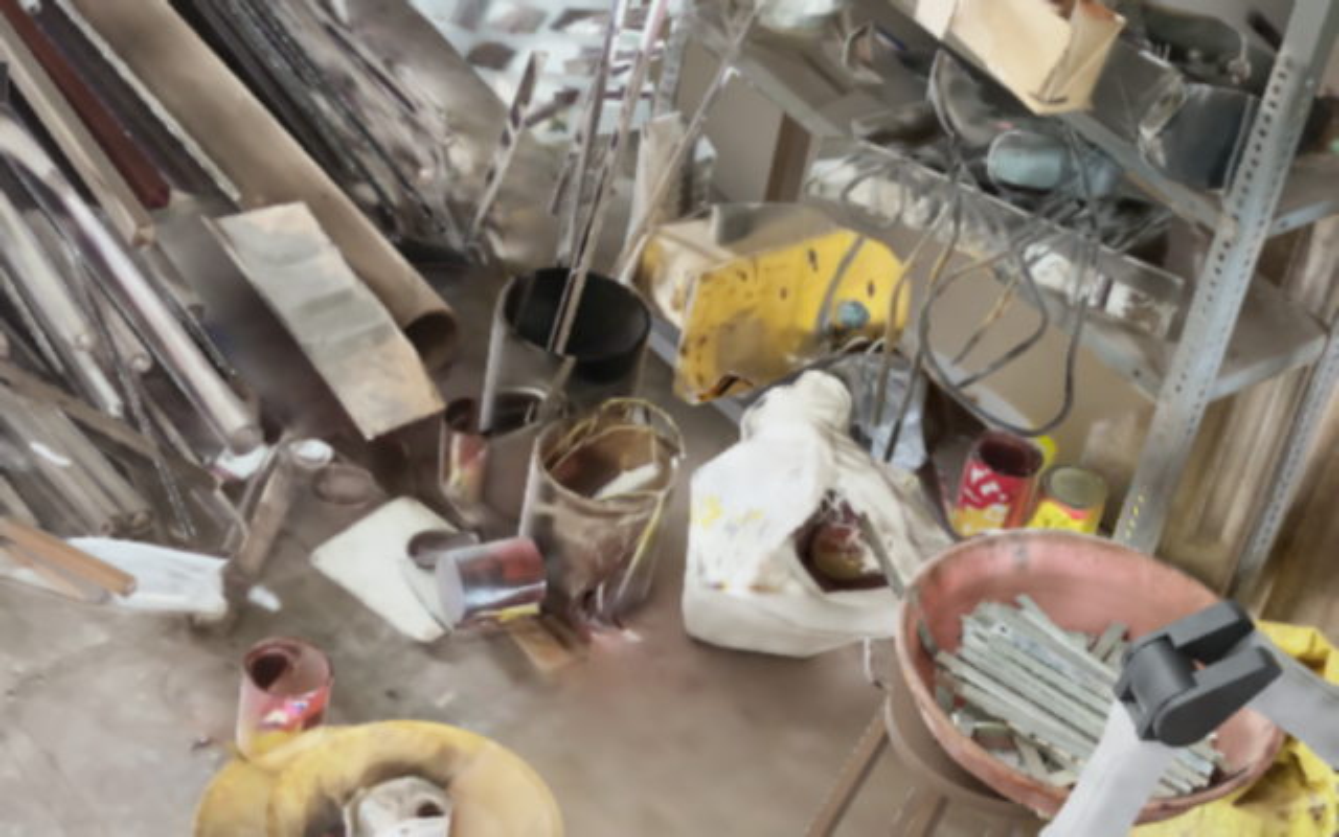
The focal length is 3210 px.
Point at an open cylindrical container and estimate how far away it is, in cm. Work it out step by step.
Position in the image: (603, 545)
Edges: (527, 486), (664, 525)
Size in pixels = √((664 − 527)² + (525 − 486)²) = 142 px
Actual size ≈ 20.2 cm
Distance from the camera = focal length × actual size / size in pixels = 3210 × 20.2 / 142 = 456.6 cm
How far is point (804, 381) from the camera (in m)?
4.391
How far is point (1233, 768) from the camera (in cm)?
353.1
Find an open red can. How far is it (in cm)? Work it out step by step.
Position in the image: (266, 739)
Edges: (277, 772), (291, 636)
Size in pixels = √((291 − 277)² + (772 − 636)²) = 137 px
Actual size ≈ 18.1 cm
Distance from the camera = focal length × actual size / size in pixels = 3210 × 18.1 / 137 = 424.1 cm
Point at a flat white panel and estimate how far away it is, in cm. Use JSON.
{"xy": [371, 555], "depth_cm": 460.5}
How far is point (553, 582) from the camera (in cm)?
456.3
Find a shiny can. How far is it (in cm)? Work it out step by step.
Position in the image: (484, 586)
Edges: (437, 590), (543, 568)
Size in pixels = √((543 − 437)² + (590 − 568)²) = 108 px
Actual size ≈ 15.5 cm
Distance from the camera = focal length × actual size / size in pixels = 3210 × 15.5 / 108 = 460.7 cm
